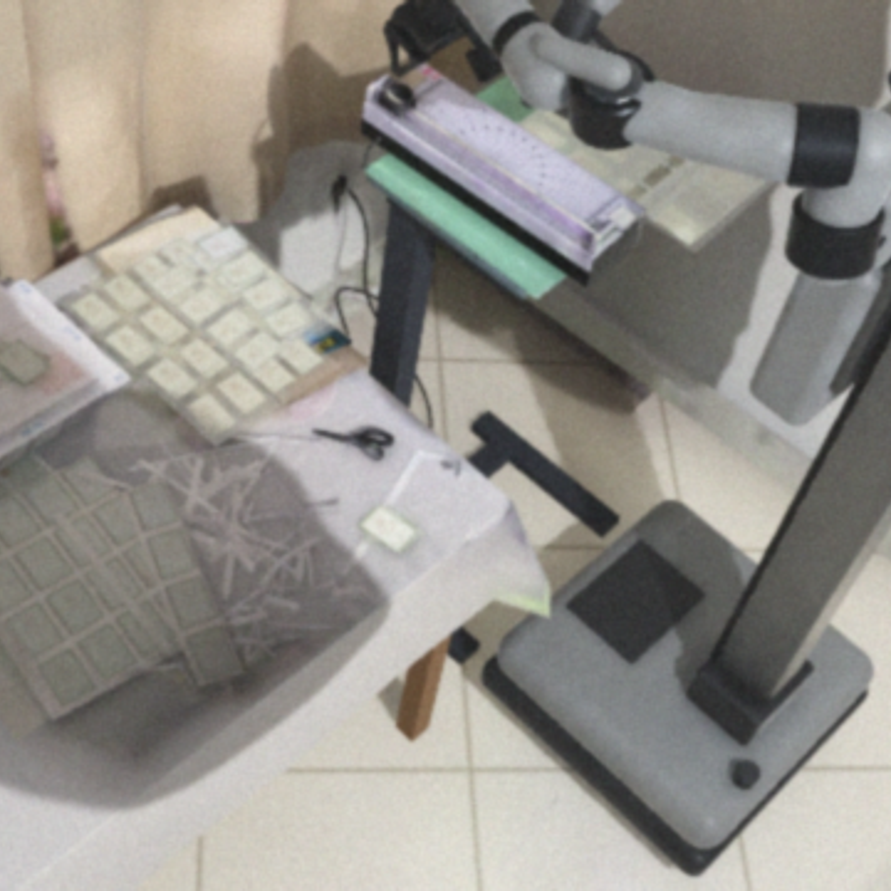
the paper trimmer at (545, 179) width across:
0.13 meters
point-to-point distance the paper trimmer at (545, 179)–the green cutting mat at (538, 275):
0.13 meters
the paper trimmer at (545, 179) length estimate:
0.41 meters
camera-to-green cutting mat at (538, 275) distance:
1.97 meters
